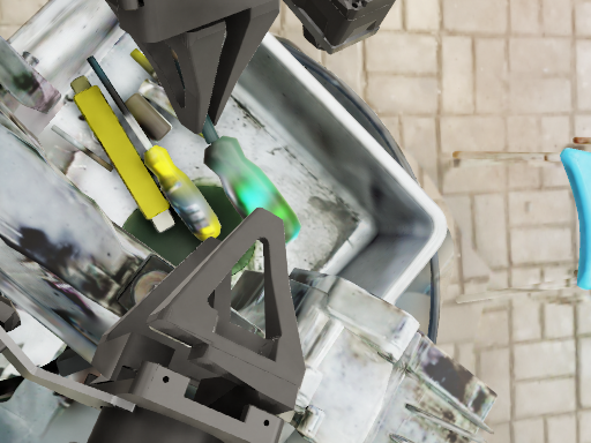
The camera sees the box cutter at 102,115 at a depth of 60.2 cm.
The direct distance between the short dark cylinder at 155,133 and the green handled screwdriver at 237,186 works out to 30.7 cm.
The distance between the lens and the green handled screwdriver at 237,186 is 32.5 cm.
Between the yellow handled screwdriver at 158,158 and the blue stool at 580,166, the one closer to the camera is the yellow handled screwdriver.
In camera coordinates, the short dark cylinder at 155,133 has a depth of 60.7 cm.
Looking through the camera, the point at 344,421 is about 40.0 cm away.
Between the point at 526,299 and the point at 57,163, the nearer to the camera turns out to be the point at 57,163.
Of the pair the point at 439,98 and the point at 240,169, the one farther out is the point at 439,98.
